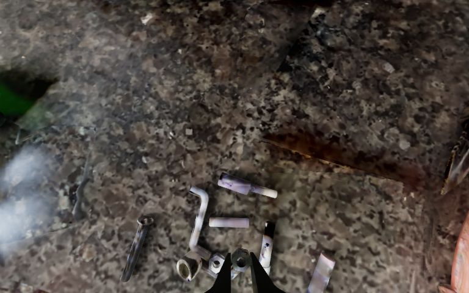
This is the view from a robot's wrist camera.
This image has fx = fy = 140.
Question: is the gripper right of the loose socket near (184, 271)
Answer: yes

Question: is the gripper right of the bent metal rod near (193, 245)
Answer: yes

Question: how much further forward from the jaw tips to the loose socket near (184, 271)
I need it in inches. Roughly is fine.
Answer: 1in

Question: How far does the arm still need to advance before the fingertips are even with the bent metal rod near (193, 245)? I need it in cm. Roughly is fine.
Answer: 3cm

